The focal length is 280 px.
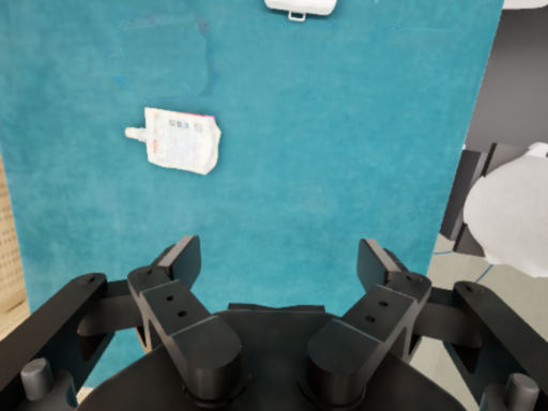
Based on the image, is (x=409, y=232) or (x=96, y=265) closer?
(x=409, y=232)

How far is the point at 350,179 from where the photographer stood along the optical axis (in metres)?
0.418

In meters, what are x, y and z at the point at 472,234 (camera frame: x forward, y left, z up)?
(0.423, -0.304, -0.045)

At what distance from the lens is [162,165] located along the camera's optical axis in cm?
41.6

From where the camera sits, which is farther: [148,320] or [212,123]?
[212,123]

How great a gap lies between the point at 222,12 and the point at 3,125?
378 mm

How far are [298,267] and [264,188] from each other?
14.5cm

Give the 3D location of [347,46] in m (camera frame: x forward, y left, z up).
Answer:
(0.368, -0.098, 0.212)

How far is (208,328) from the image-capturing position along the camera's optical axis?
0.215 feet

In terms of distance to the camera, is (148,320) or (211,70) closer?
(148,320)

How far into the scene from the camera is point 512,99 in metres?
0.862

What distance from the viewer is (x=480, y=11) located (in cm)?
34.8

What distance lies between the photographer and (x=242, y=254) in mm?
465

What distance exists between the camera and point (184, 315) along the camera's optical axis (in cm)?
7.6

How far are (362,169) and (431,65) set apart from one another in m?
0.161

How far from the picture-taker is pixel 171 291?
8.4 centimetres

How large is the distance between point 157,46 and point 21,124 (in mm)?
250
